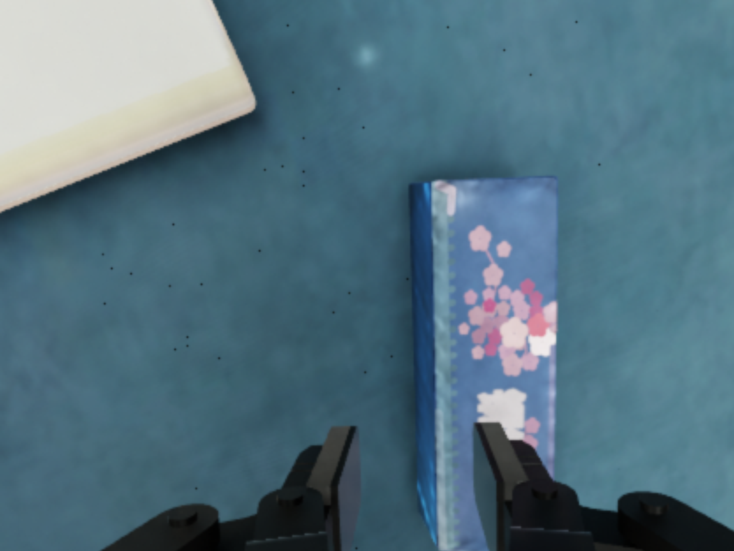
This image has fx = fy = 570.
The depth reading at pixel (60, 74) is 7.8 inches.
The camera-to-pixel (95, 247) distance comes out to 9.9 inches.
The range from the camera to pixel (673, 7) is 10.6 inches.
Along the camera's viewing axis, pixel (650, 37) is 10.6 inches out.
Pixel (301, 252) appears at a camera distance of 10.3 inches.
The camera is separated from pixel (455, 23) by 10.2 inches.
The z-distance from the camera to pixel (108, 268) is 9.9 inches.
